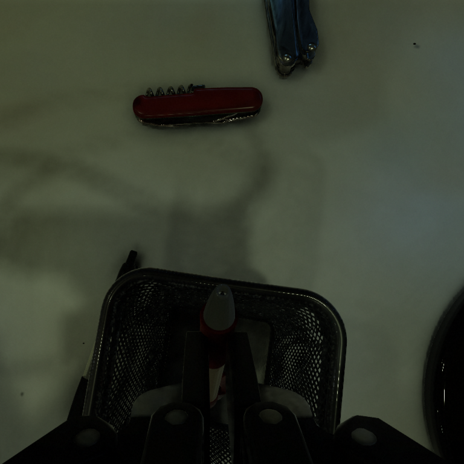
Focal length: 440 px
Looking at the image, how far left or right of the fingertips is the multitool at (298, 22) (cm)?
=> 6.3 cm to the right
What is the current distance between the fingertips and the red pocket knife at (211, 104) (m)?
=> Around 0.208 m
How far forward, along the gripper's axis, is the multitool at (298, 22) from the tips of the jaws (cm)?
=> Around 21.3 cm
